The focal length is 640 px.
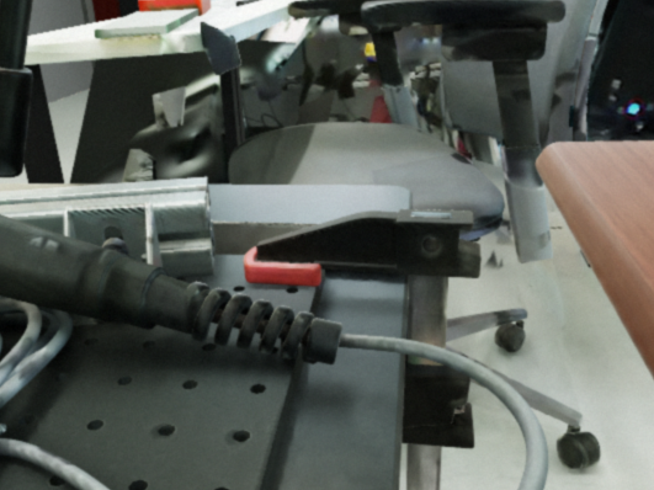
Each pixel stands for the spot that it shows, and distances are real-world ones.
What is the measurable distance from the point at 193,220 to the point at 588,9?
87.4 centimetres

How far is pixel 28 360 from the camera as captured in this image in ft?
0.704

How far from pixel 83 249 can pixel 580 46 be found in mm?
942

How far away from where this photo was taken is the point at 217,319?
0.780 ft

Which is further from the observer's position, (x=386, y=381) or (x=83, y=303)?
(x=386, y=381)

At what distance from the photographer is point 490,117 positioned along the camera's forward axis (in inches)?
52.86

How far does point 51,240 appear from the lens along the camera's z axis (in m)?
0.227

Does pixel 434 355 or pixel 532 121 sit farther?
pixel 532 121

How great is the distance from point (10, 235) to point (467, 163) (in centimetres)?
106.3

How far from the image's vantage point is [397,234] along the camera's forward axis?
0.284 metres

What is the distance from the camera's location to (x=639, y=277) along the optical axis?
25.4cm

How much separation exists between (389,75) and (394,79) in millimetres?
15

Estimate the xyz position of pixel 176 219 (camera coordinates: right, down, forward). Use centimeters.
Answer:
(-7.0, -1.2, 29.4)

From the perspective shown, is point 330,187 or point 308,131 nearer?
point 330,187

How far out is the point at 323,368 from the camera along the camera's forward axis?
10.16 inches

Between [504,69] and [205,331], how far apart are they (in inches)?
31.31

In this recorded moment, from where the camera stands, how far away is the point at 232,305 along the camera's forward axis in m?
0.231

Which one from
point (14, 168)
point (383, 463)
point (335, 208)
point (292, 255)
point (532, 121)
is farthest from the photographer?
point (532, 121)

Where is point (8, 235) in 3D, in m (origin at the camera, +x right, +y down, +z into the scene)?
(-0.115, -0.003, 0.222)

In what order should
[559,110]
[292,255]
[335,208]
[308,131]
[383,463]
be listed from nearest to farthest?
[383,463]
[292,255]
[335,208]
[559,110]
[308,131]

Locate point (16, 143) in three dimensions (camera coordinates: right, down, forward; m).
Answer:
(-0.183, -0.060, 0.368)

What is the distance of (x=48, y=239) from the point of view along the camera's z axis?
0.227m

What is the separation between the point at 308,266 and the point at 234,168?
983 millimetres
